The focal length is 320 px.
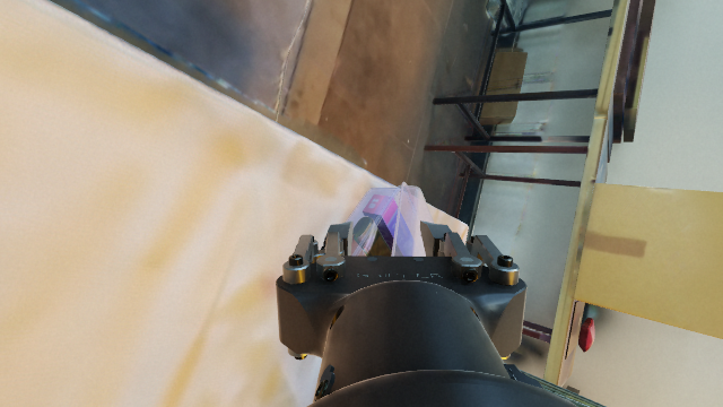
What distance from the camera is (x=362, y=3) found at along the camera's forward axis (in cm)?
120.5

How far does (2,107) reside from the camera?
0.12 m

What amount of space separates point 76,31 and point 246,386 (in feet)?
0.72

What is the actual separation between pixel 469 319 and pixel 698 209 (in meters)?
1.25

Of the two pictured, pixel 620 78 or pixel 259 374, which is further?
pixel 620 78

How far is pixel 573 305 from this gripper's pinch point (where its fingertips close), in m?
1.13

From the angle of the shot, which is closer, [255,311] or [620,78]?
[255,311]

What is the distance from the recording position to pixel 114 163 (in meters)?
0.15

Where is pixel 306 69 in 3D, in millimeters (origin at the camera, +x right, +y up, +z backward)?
(-178, 436, -1056)

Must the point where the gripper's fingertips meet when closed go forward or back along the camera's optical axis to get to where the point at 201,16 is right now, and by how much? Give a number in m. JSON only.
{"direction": "forward", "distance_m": 0.568}

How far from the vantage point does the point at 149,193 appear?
164mm

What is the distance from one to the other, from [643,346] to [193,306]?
5.985 feet

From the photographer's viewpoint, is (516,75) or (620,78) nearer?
(620,78)

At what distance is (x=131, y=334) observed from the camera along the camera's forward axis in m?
0.17

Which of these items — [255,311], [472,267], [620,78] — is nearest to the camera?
[472,267]

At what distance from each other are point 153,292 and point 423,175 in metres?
1.56

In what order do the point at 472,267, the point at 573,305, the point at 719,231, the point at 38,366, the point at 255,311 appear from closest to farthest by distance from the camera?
the point at 472,267, the point at 38,366, the point at 255,311, the point at 719,231, the point at 573,305

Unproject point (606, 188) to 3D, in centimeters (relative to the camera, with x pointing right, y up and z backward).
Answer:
(80.2, 5.0, -106.3)

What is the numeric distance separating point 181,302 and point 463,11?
2.05m

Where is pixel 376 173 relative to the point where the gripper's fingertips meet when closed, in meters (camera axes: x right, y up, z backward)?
(0.047, 0.143, -1.148)

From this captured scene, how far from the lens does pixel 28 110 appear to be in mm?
128

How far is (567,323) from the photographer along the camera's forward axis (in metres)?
1.05

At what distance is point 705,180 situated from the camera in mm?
1371

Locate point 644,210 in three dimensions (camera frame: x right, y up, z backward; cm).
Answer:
(86.5, -2.2, -99.1)

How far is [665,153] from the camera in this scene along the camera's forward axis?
1469 mm

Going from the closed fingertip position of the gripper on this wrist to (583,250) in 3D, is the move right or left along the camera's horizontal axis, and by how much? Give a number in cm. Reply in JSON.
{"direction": "right", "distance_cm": 70.6}

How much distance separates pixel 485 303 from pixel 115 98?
178 millimetres
